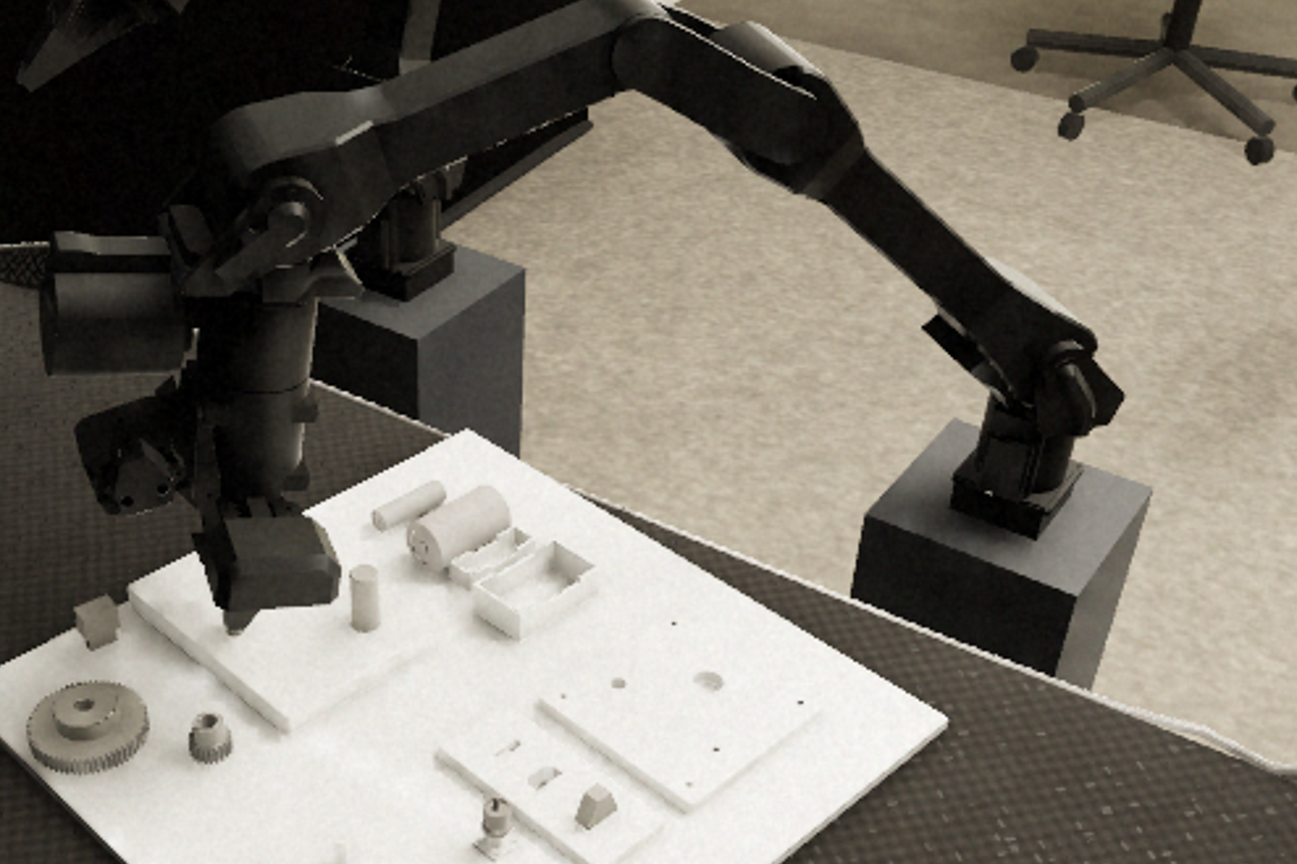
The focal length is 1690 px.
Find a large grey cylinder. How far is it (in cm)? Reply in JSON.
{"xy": [468, 531], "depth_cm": 100.1}
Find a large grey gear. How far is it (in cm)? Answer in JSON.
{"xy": [74, 734], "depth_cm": 87.3}
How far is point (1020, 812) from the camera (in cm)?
86.9
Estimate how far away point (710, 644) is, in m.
0.95
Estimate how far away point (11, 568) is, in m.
1.02
